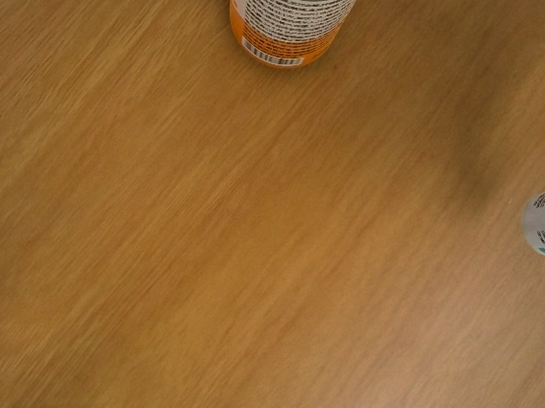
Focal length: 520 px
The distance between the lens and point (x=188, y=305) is 0.24 meters.
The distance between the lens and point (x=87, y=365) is 0.24 meters.
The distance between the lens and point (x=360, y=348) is 0.25 meters.
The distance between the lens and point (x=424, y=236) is 0.26 meters.
